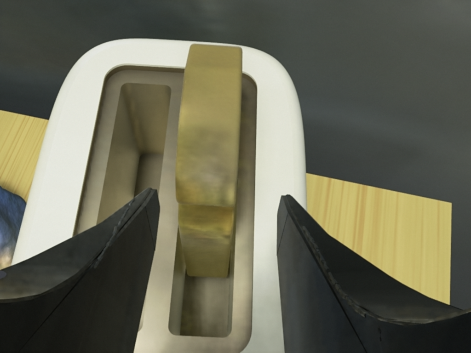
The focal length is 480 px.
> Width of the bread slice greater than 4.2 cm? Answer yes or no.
No
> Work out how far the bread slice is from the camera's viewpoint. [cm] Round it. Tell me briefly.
The camera depth at the bread slice is 19 cm.
